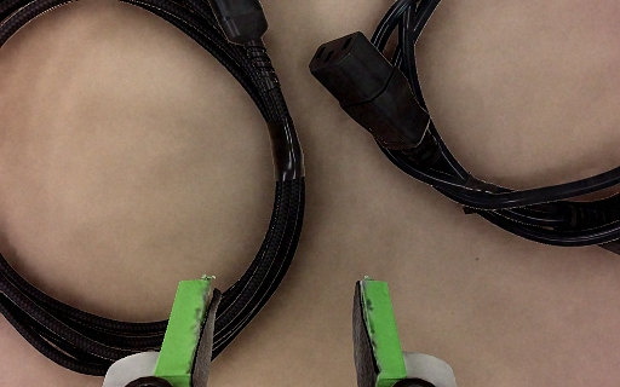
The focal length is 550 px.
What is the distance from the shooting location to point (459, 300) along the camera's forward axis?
0.248m

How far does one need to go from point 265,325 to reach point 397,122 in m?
0.109

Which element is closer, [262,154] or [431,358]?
[431,358]

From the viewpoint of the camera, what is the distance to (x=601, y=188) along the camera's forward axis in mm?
217

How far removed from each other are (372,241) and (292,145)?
0.060 meters

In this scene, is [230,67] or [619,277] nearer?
[230,67]

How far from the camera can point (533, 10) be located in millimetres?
231

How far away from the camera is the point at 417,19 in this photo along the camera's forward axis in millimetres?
215

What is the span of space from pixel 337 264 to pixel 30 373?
14.4 centimetres

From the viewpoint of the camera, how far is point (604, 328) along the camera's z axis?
0.833 feet

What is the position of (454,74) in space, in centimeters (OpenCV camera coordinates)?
(6.2, -5.1, 23.4)

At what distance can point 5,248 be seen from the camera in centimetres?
23.5

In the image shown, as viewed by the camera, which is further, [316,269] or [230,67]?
[316,269]

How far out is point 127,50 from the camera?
0.740 feet

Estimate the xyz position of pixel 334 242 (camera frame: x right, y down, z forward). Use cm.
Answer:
(1.1, 2.2, 24.2)

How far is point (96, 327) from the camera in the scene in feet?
0.769

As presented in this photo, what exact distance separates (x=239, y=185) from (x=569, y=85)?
149 millimetres

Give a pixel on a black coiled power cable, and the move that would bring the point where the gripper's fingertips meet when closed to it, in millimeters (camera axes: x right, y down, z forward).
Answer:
[354,62], offset (22, -77, 28)
